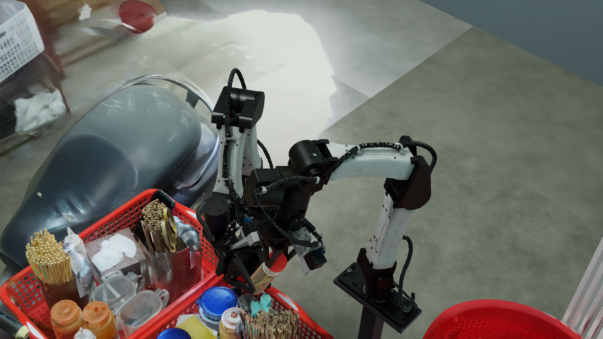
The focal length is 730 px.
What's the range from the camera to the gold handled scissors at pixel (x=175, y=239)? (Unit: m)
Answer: 1.68 metres.
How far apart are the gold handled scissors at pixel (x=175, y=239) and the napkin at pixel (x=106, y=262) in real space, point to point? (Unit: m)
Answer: 0.19 metres.
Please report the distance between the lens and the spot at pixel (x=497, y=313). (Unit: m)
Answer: 1.86 metres.
